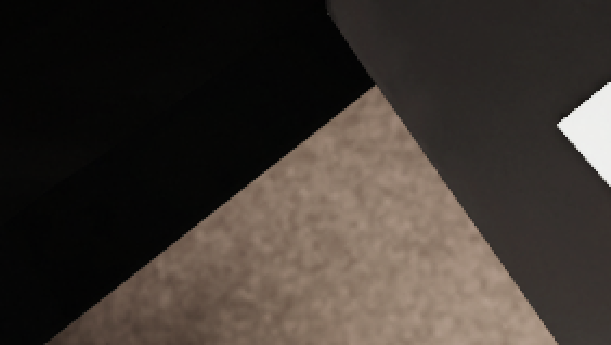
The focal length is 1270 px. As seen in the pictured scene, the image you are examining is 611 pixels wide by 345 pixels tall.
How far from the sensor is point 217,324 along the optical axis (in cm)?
188.5

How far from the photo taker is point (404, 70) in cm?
107.8

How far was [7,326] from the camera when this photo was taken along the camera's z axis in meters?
1.955

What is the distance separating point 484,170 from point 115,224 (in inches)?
39.76

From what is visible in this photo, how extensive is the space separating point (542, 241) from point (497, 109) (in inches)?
4.60

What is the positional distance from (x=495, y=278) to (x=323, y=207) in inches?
10.84

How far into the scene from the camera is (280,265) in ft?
6.168

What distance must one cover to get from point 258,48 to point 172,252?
338 millimetres

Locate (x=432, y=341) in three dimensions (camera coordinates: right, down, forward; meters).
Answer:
(0.179, 0.238, 1.793)

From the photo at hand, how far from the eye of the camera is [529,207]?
40.21 inches

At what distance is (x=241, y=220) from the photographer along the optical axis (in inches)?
75.34

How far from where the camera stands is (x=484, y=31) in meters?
1.067

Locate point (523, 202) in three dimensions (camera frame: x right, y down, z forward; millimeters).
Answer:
(175, 24, 1024)

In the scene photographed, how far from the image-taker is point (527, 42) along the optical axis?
1.054 m

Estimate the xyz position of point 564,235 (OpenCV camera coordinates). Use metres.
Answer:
(0.205, 0.050, 1.009)

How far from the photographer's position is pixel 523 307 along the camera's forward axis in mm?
1770

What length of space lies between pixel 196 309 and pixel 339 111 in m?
0.364
